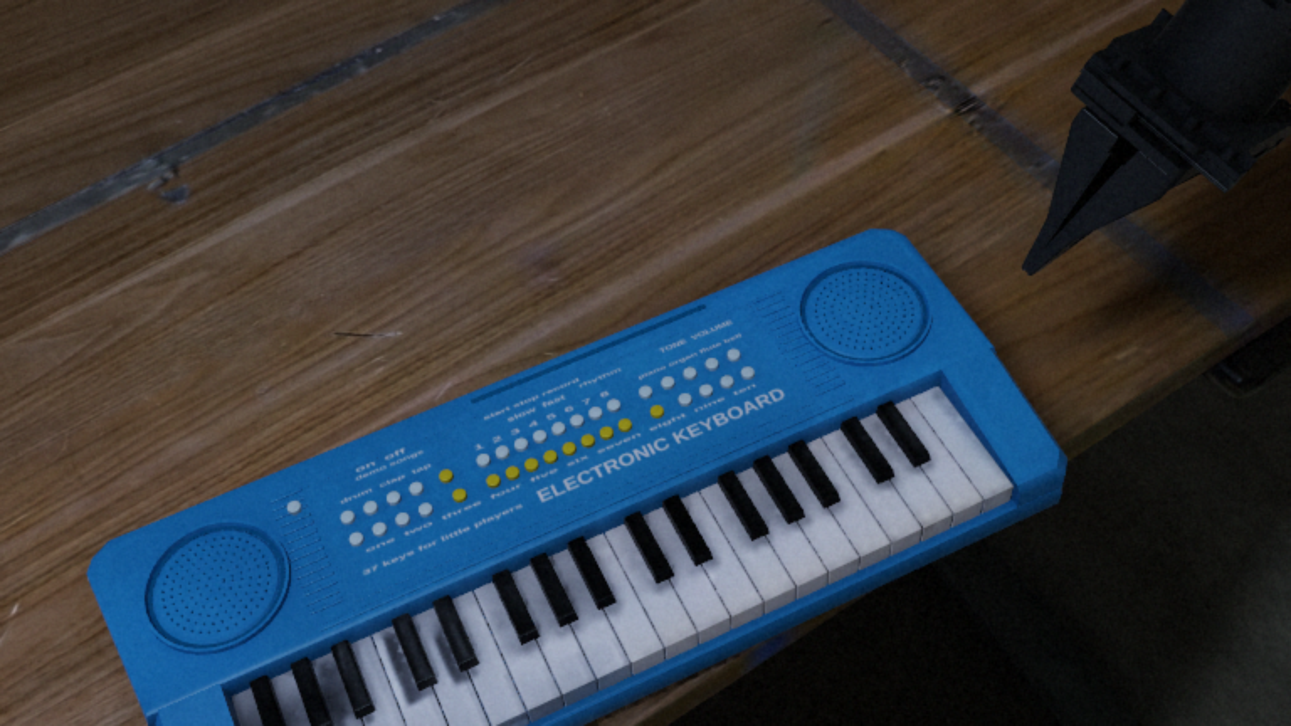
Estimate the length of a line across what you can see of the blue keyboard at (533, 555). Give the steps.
Physical size ≈ 42.5 cm
Edge pixels: (144, 715), (1003, 363)
Apparent size = √((1003 − 144)² + (715 − 363)²) = 928 px
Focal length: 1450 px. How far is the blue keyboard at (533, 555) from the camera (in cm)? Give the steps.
Distance = focal length × physical size / apparent size = 1450 × 42.5 / 928 = 66.4 cm
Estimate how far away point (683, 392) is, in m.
0.706
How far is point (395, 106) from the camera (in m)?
0.908
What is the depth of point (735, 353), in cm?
71.4
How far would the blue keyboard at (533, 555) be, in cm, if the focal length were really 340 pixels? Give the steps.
Distance = focal length × physical size / apparent size = 340 × 42.5 / 928 = 15.6 cm
